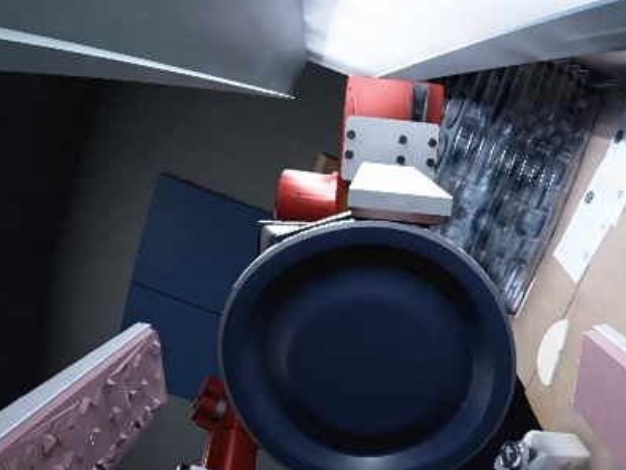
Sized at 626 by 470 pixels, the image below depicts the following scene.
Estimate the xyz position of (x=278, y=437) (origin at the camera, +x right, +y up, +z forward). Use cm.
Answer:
(-0.9, -4.8, 10.0)

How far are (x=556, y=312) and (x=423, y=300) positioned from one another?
65.1 centimetres

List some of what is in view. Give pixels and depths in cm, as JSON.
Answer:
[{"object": "cream half disc", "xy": [547, 364], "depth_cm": 59.9}, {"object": "dispenser bottle", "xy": [548, 446], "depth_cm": 45.7}, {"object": "printed paper sheets", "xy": [599, 199], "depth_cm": 59.4}, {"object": "dark round disc", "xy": [428, 348], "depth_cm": 9.4}]

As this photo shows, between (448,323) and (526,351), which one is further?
(526,351)

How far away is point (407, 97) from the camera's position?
0.605ft

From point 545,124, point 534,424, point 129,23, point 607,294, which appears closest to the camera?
point 129,23

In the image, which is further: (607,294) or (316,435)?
(607,294)

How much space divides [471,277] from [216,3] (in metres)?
0.11

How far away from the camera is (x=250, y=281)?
0.09m

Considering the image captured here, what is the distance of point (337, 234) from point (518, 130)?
0.67 m

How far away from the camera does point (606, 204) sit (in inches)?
22.67

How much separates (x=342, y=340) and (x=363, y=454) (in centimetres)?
3.2

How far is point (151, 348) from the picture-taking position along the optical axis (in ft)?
0.31

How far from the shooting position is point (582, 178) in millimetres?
662

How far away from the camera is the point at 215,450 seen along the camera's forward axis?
0.62 m

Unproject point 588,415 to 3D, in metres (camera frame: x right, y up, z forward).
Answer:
(0.057, -0.041, 0.079)

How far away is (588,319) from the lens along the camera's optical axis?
549 mm

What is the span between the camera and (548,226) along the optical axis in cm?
70.1
